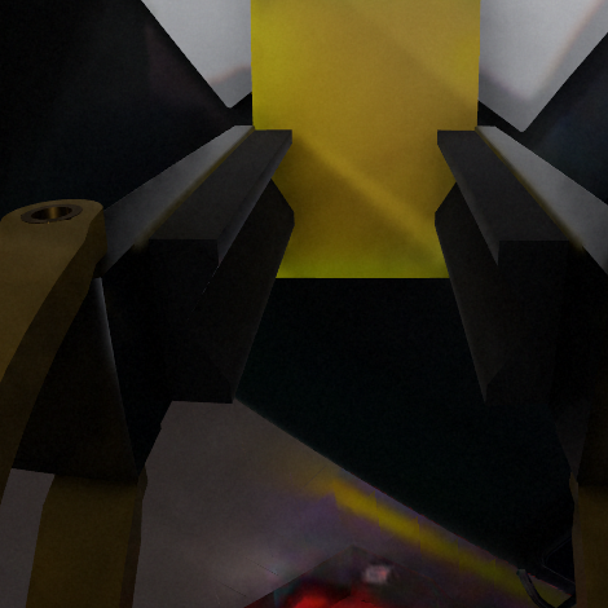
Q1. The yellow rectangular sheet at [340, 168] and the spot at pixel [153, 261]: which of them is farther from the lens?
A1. yellow rectangular sheet at [340, 168]

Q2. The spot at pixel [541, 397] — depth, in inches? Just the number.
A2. 2.8

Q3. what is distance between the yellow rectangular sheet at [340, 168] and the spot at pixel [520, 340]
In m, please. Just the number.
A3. 0.071

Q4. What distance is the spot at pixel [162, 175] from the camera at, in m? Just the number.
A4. 0.091

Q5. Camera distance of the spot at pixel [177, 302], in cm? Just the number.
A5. 7.1

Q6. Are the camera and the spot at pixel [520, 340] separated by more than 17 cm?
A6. no

